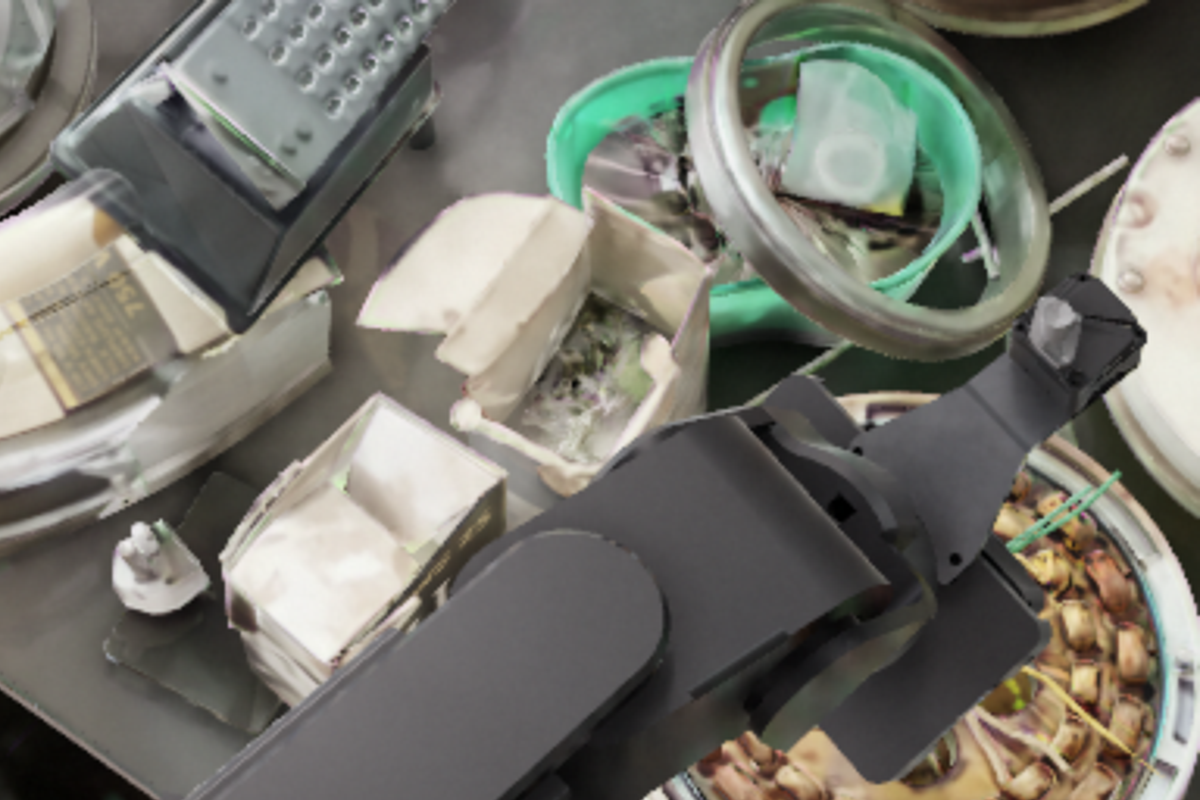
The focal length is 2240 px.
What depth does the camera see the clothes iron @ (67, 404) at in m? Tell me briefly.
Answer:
0.83m or so.
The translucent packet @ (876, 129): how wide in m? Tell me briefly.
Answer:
About 0.05m, judging by the image.
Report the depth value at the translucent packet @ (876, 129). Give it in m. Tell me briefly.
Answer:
Depth: 0.83m.
